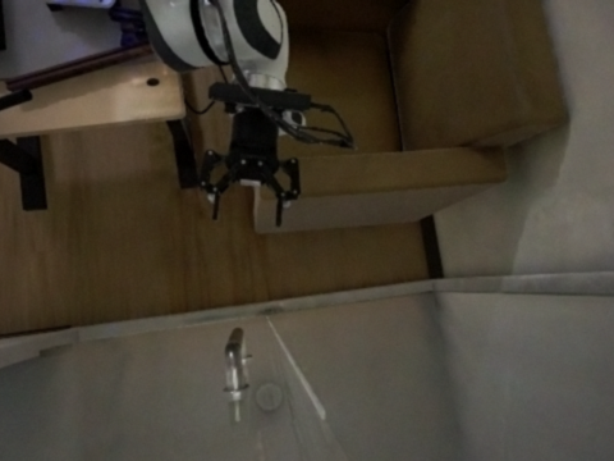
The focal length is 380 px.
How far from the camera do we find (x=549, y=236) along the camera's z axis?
1060 millimetres

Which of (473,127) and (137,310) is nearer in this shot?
(473,127)

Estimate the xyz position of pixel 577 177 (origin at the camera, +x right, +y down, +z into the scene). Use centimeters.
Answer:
(66.5, -13.1, 95.4)

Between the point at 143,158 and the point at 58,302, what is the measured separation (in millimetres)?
684

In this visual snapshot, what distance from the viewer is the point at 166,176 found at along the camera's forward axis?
64.37 inches

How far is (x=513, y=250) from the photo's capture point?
1205 millimetres

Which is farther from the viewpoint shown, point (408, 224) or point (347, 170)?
point (408, 224)

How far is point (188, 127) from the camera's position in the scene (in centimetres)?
157.9

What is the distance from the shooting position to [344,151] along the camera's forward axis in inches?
49.79

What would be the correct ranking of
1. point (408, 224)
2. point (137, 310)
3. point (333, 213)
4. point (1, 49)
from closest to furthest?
point (1, 49)
point (333, 213)
point (137, 310)
point (408, 224)

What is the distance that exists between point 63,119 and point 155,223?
0.770 m

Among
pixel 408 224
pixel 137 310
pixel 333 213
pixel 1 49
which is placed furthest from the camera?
pixel 408 224

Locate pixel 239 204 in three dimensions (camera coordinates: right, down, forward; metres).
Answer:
(-0.298, -0.116, 1.665)

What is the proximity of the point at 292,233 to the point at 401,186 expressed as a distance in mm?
750

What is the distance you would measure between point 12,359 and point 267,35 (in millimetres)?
1128

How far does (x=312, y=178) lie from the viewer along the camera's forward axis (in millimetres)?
981

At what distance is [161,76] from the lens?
0.921 metres

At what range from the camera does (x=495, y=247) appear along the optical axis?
1288 mm

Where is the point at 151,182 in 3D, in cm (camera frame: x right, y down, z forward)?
(-67.3, -20.7, 162.1)

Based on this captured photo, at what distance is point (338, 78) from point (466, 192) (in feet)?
1.864

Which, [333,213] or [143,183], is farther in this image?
[143,183]

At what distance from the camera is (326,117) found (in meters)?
1.265

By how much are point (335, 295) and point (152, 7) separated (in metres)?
1.315
